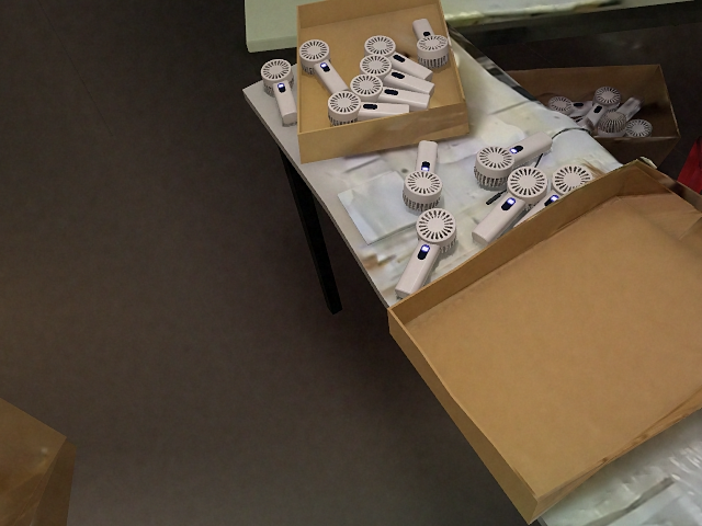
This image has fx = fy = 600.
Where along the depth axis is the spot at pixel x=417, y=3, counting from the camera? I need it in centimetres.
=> 126.8 cm
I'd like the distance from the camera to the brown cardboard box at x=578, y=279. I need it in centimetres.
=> 85.0 cm
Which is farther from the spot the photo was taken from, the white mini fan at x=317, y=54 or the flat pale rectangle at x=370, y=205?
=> the white mini fan
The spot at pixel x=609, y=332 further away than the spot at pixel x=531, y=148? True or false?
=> false
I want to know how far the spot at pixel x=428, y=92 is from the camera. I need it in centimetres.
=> 107.9 cm
